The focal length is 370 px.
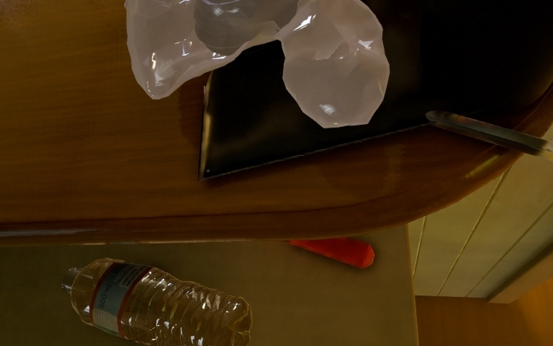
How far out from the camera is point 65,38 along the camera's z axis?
0.32 metres

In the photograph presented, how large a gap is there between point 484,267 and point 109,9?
819 millimetres

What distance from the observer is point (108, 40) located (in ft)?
0.99

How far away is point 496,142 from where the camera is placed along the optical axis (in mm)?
173

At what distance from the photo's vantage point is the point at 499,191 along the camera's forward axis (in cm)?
46.2

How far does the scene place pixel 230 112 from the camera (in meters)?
0.22

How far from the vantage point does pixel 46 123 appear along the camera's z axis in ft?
0.90

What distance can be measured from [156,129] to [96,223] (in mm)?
69

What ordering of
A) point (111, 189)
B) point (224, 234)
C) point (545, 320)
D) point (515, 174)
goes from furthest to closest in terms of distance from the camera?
point (545, 320)
point (515, 174)
point (111, 189)
point (224, 234)

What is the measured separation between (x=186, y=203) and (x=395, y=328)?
0.19m

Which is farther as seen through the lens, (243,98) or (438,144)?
(243,98)

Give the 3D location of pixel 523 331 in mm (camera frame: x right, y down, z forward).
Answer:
(670, 428, 990)

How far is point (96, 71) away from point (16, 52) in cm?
10.8

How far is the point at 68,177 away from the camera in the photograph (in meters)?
0.24

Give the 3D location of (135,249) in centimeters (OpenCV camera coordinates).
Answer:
(-14.9, 8.0, 38.5)

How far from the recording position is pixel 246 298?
0.33m

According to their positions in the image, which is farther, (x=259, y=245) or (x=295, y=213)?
(x=259, y=245)

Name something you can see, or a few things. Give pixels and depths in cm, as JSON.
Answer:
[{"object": "clear water bottle", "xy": [152, 309], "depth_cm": 29.6}]
